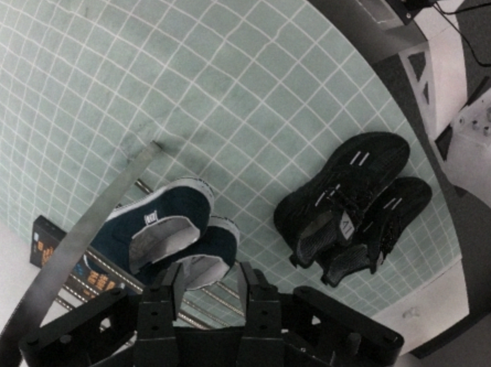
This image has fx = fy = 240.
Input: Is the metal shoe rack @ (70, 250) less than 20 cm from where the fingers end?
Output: Yes
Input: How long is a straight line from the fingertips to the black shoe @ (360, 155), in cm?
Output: About 28.6 cm
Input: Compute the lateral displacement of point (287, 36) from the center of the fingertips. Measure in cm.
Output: Right: 10.1 cm
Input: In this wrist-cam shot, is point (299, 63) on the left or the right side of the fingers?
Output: Right
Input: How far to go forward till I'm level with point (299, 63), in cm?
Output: About 15.9 cm
